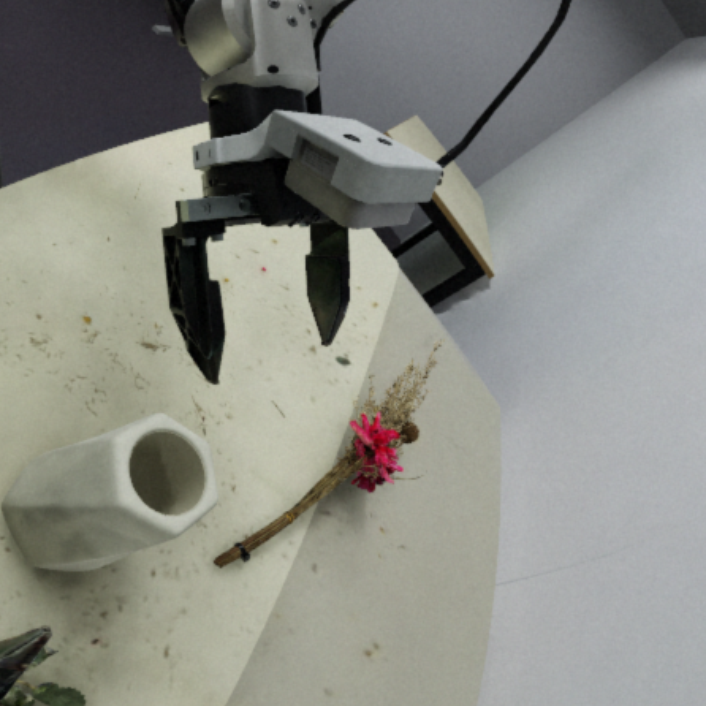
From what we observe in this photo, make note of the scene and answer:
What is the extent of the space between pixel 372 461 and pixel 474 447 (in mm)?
383

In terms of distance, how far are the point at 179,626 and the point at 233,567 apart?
6.3 cm

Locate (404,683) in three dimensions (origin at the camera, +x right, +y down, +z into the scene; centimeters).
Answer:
(7.1, 33.9, 37.2)

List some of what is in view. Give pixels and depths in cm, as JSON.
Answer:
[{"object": "white vase", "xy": [141, 505], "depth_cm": 12.3}]

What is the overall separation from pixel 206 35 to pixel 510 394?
1.045m

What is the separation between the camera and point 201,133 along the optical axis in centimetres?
50.4

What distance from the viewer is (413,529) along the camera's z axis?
0.493m

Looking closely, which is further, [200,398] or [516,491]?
[516,491]

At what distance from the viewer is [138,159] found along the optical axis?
0.390 meters

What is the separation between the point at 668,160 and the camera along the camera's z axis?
49.62 inches

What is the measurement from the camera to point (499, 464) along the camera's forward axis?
0.797 m

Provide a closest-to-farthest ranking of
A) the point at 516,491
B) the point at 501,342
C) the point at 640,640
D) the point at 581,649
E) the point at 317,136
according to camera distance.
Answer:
the point at 317,136, the point at 640,640, the point at 581,649, the point at 516,491, the point at 501,342

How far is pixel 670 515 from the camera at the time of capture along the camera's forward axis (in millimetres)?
529

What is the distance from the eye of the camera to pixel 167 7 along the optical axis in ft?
0.832

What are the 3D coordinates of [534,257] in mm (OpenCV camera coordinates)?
(692, -341, 1553)

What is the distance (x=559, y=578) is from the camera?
1.935ft

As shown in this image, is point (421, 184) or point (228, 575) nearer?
point (421, 184)

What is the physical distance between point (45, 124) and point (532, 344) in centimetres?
179.4
